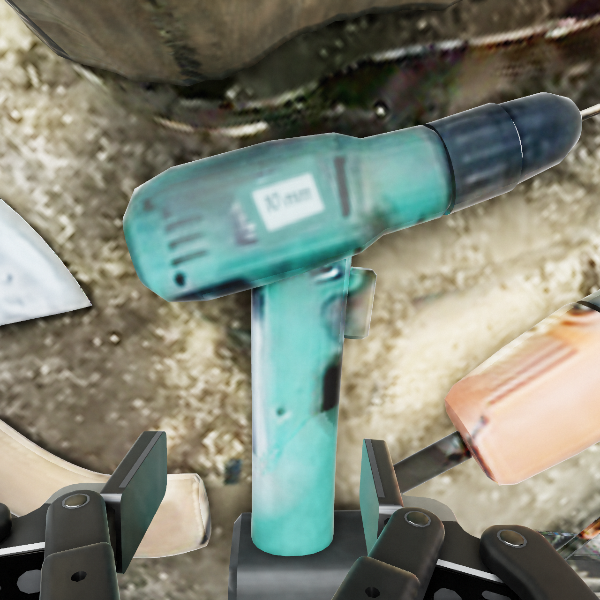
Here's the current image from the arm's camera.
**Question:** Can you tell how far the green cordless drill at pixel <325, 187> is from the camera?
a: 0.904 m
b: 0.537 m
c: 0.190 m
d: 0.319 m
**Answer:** c

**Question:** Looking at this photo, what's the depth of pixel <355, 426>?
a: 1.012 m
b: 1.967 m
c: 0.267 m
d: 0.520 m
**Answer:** c

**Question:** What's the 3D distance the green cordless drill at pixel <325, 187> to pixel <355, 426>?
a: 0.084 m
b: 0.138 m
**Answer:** b

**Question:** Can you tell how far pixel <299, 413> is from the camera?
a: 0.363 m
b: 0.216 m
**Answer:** b

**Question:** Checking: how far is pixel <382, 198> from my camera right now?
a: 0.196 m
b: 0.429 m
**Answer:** a

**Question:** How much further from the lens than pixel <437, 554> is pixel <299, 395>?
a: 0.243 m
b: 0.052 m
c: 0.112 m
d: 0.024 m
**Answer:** c

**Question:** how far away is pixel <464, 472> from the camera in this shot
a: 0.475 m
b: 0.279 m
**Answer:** b

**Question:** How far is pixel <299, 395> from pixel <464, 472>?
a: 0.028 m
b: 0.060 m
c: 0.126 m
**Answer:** c

